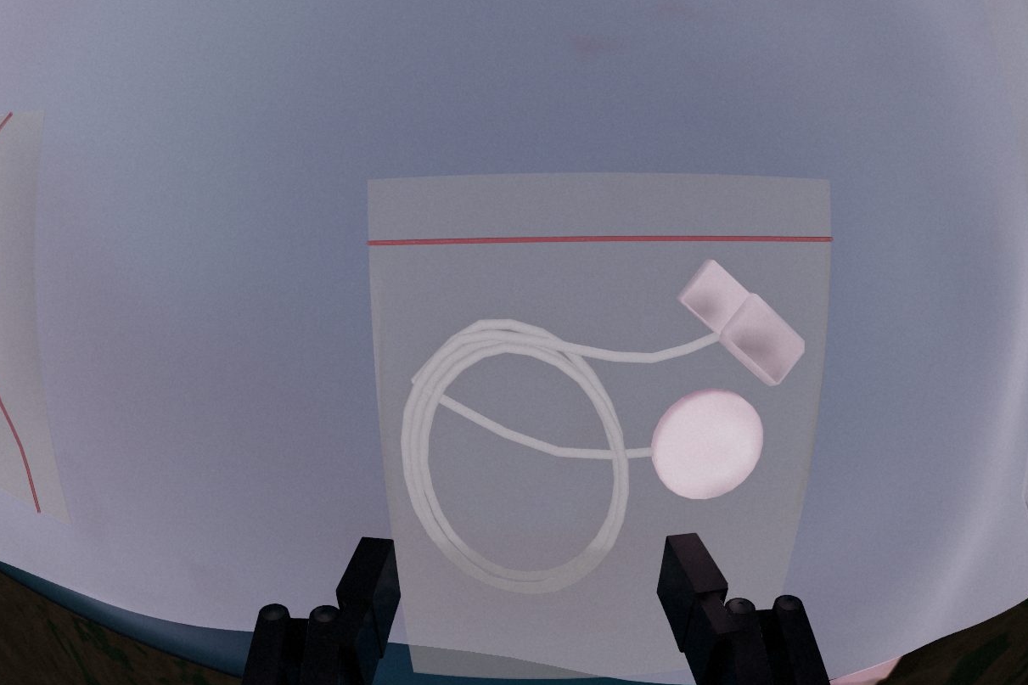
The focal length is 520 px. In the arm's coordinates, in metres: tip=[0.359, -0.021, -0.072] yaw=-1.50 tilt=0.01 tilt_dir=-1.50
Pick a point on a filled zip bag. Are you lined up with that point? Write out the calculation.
Filled zip bag: pixel (698, 333)
Spot straight below the gripper: (527, 534)
Offset right in the image ~ 0.038 m
Offset up in the image ~ 0.053 m
Image right, in the arm's axes = (cos(yaw), sin(yaw)) = (cos(-1.50), sin(-1.50)) = (0.071, -0.997)
Image up, in the arm's axes = (-sin(yaw), cos(yaw)) = (0.997, 0.071)
Move = offset right * image right + offset up * image up = 0.038 * (0.071, -0.997) + 0.053 * (0.997, 0.071) = (0.056, -0.034) m
Goal = tip + move = (0.359, -0.021) + (0.056, -0.034) = (0.415, -0.055) m
Distance to move = sqrt(0.056**2 + (-0.034)**2) = 0.066 m
Lined up (within 0.02 m)? 0.066 >= 0.02, so no
